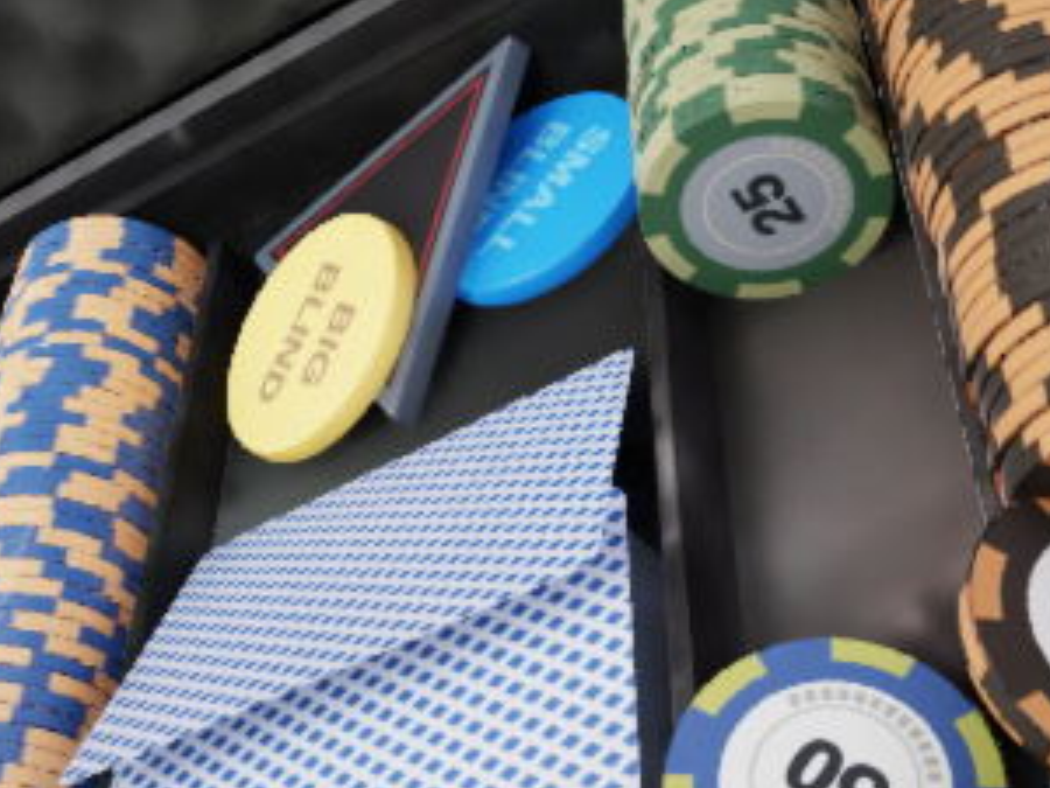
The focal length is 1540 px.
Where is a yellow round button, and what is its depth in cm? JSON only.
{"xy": [313, 341], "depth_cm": 28.1}
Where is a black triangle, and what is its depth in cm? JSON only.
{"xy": [404, 183], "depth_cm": 29.4}
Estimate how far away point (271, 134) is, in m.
0.304
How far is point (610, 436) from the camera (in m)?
0.228
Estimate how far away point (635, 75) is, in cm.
24.7
